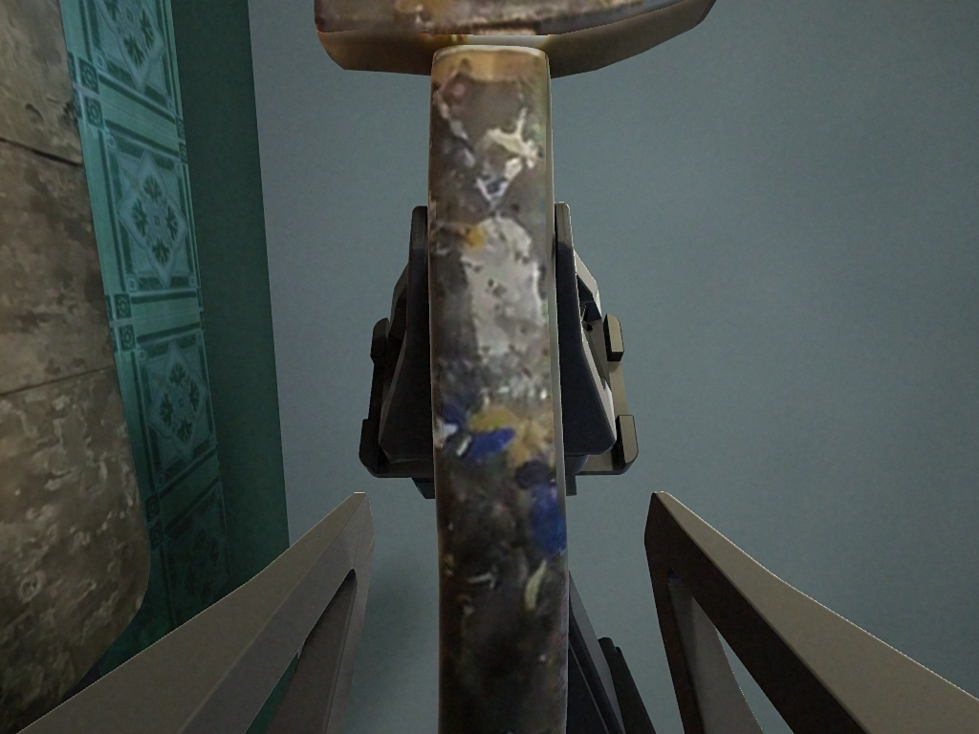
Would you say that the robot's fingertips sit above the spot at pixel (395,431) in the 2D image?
no

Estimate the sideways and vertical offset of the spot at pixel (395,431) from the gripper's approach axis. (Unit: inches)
left 1.4 and down 0.7

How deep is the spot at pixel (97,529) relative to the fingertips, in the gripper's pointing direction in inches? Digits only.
3.8

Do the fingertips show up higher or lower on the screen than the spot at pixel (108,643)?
higher

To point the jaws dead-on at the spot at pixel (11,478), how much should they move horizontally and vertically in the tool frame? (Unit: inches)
left 7.4 and down 2.2

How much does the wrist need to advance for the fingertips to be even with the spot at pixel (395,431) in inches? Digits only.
2.0

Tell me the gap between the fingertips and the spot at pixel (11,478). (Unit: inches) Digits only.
8.2

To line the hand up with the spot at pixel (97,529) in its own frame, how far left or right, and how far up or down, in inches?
left 7.6 and down 4.3

